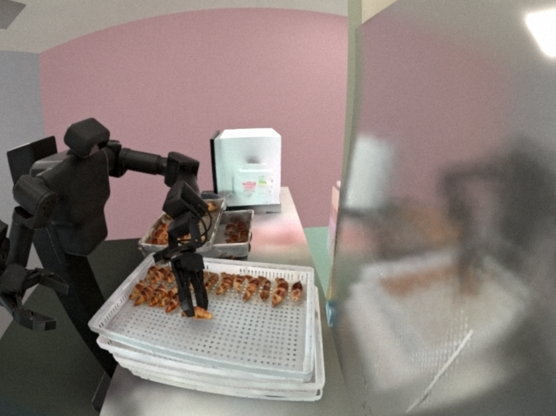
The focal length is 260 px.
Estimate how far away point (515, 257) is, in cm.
18.3
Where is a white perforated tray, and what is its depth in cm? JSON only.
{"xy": [244, 365], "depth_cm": 51.6}
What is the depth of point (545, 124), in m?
0.128
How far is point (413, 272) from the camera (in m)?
0.387
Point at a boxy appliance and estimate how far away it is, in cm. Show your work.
Location: (242, 185)
Edge pixels: (211, 171), (280, 171)
Size in the image = 280 - 211 = 69 px
True size: about 44.1 cm
Depth = focal length * true size / size in the image = 260 * 44.1 / 69 = 166.2 cm
